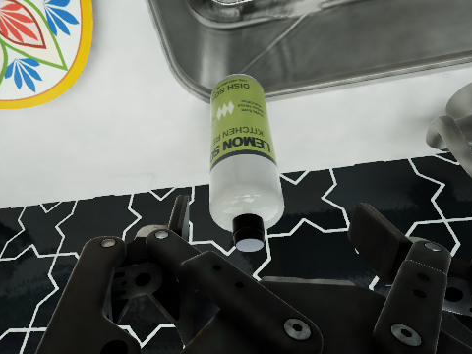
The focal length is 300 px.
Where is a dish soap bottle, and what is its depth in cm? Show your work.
Location: (248, 121)
Endpoints: (209, 152), (275, 152)
Size in pixels = 275 - 209 = 66 px
Real size ~ 5.9 cm
Depth = focal length * real size / size in pixels = 300 * 5.9 / 66 = 26.8 cm
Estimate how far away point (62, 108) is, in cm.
37.8
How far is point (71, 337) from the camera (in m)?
0.069
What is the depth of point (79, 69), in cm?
31.0
